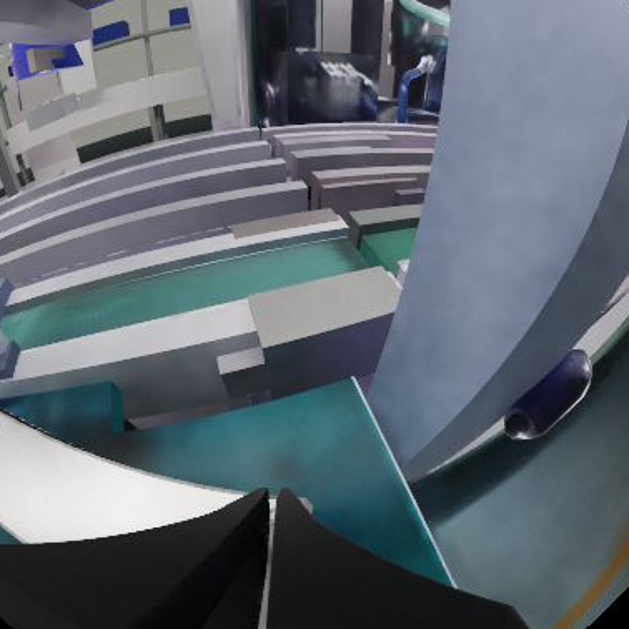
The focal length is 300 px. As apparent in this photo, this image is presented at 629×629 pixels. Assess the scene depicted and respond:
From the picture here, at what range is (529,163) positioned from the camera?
0.128 feet

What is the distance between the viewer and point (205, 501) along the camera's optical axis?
0.279 ft

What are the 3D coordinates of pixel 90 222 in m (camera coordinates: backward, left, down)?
(-0.278, 0.263, -0.105)

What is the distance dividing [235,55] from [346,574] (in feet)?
3.803

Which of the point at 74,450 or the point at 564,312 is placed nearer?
the point at 564,312

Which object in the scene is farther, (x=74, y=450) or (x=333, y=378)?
(x=333, y=378)

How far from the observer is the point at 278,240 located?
0.206 m

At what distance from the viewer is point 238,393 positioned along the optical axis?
163mm

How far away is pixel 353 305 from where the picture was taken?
0.520 feet

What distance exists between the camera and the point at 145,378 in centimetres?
14.9

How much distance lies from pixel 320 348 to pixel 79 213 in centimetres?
32.3

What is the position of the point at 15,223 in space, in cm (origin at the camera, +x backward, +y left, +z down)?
(-28.2, 44.8, -12.7)

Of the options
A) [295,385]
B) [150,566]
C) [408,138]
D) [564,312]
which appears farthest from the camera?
[408,138]

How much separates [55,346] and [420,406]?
0.191 meters

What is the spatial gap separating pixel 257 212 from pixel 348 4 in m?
1.089

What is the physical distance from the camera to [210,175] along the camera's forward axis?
30.1cm

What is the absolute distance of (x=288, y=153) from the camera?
0.363 m

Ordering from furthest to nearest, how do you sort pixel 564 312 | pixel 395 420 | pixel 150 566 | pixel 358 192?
pixel 358 192
pixel 395 420
pixel 564 312
pixel 150 566

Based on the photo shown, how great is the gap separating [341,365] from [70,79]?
1086mm

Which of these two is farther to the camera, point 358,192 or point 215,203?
point 358,192

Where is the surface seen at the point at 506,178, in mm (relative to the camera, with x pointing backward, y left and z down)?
(-45, -36, -24)

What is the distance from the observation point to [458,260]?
0.066 meters
